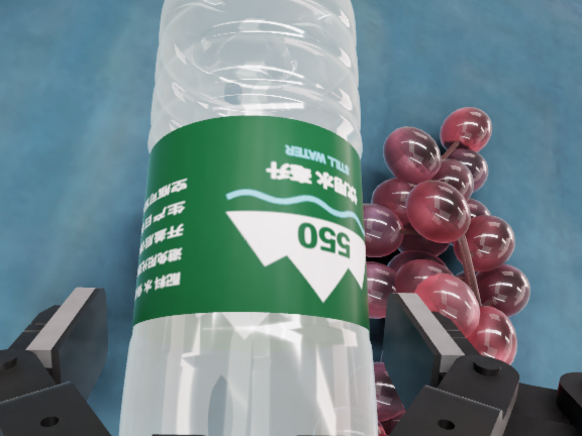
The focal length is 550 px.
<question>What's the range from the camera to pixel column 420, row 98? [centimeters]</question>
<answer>~24.5 cm</answer>
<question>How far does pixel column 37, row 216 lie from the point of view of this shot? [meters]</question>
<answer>~0.171 m</answer>
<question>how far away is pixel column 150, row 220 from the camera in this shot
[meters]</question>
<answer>~0.141 m</answer>
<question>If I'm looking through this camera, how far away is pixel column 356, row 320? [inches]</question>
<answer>~5.2 in</answer>
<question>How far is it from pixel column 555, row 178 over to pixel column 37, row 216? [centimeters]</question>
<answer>~21.9 cm</answer>
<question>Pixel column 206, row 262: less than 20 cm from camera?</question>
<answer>yes</answer>
